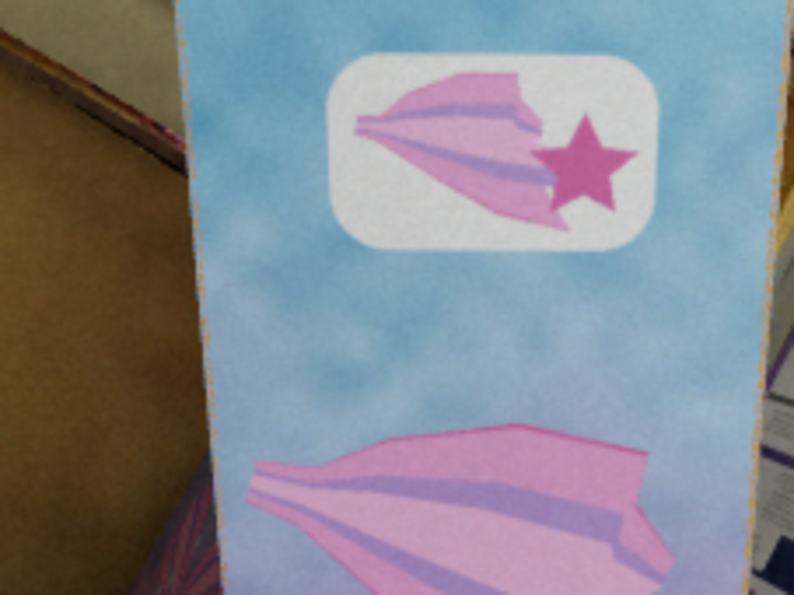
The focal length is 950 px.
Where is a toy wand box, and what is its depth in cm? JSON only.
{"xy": [417, 474], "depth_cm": 14.8}
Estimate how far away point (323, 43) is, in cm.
13.2
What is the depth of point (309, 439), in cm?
14.7
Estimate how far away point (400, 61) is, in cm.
13.2
